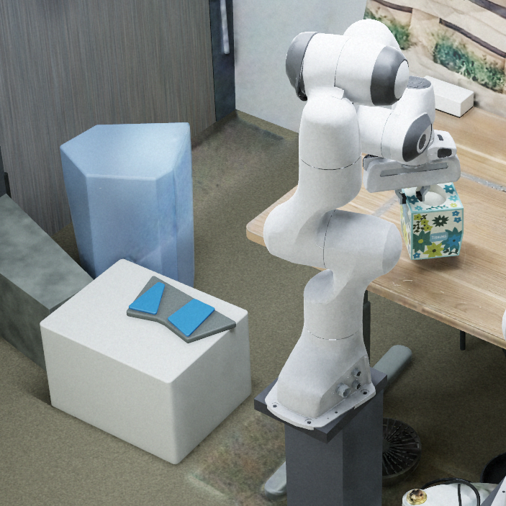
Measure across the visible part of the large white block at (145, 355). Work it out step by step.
Actual size ≈ 55.4 cm
Endpoints: (53, 311), (241, 402)
Apparent size = √((241 − 53)² + (402 − 311)²) = 209 px
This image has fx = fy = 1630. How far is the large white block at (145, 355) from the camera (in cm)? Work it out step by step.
Depth = focal length × actual size ÷ apparent size = 1630 × 55.4 ÷ 209 = 432.1 cm
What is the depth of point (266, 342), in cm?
460.6
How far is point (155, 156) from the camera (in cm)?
436.1
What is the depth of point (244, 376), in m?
4.357
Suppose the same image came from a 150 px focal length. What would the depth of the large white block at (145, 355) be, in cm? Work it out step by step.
Depth = focal length × actual size ÷ apparent size = 150 × 55.4 ÷ 209 = 39.8 cm
